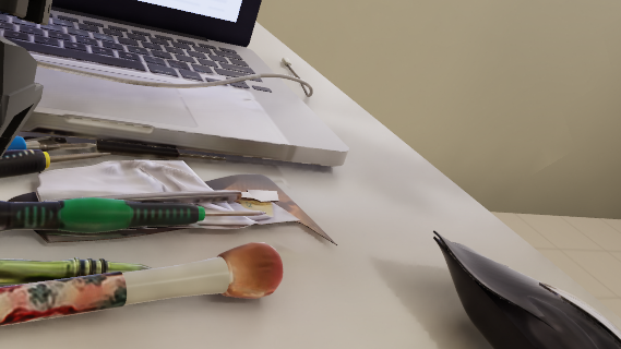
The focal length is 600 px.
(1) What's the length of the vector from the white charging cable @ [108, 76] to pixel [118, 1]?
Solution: 200 mm
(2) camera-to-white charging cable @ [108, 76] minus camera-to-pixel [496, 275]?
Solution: 70 mm
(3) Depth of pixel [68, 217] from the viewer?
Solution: 243 mm
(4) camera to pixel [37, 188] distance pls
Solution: 270 mm
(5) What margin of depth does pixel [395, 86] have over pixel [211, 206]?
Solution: 1696 mm
